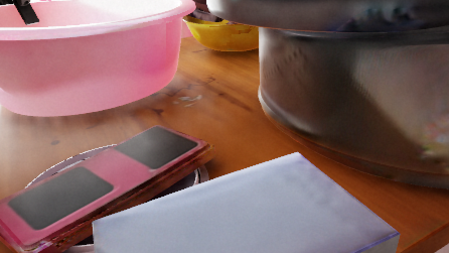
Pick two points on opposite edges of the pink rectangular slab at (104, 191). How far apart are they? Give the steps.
Actual size ≈ 16.3 cm
Opposite edges: (1, 241), (208, 142)
Size in the image = sqrt((208 - 1)^2 + (241 - 142)^2) = 229 px
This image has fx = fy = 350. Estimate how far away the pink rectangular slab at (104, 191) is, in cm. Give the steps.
Depth = focal length * actual size / size in the image = 350 * 16.3 / 229 = 24.9 cm
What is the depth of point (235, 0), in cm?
30.8
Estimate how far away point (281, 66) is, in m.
0.331
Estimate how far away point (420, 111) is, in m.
0.244
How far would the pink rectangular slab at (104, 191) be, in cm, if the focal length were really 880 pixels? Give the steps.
Depth = focal length * actual size / size in the image = 880 * 16.3 / 229 = 62.6 cm
